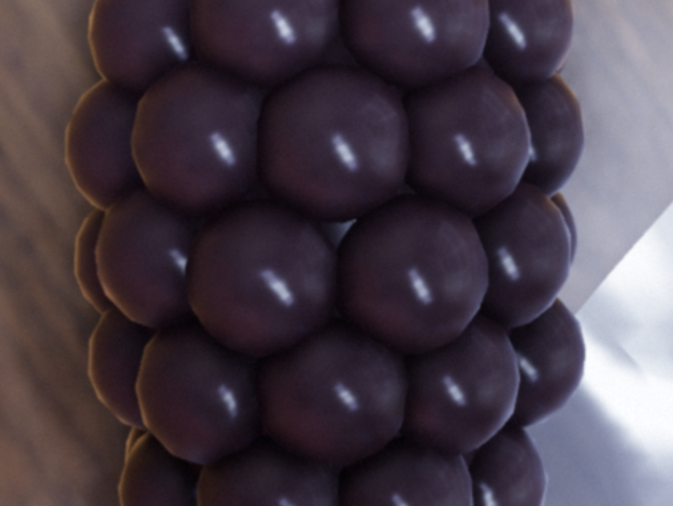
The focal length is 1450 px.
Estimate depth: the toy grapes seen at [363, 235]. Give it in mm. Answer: 151 mm
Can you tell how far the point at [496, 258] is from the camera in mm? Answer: 158 mm
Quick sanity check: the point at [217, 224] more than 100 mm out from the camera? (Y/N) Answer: Y
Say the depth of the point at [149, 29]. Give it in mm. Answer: 157 mm
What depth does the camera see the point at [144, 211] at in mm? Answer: 157 mm
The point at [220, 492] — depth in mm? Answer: 157 mm
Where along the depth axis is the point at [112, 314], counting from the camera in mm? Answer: 171 mm
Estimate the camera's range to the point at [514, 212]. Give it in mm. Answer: 159 mm
